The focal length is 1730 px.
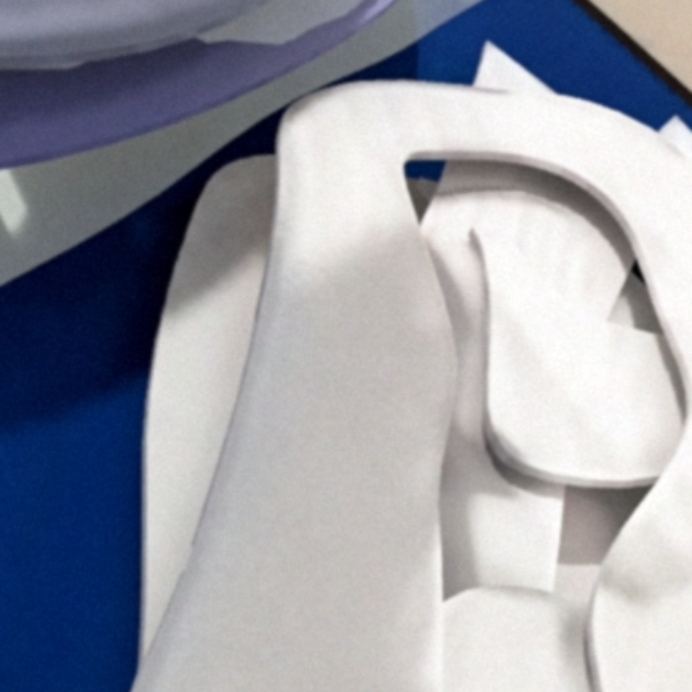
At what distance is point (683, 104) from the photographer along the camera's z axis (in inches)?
10.83

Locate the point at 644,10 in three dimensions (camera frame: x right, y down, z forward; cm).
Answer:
(4.8, -5.4, 28.2)

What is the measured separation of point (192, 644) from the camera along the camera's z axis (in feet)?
0.536

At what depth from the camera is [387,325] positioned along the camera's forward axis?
193 millimetres

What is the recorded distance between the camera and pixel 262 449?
17.7cm

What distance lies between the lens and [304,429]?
0.592ft

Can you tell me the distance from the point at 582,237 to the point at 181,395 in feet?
0.207

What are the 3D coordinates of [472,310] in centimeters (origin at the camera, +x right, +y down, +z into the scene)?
(1.5, -0.4, 21.5)

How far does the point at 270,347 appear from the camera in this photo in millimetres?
185

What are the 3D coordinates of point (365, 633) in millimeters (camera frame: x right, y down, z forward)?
(2, 28, 170)

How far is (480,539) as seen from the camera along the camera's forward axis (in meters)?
0.191

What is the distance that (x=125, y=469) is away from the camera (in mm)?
196

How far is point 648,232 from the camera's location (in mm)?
229
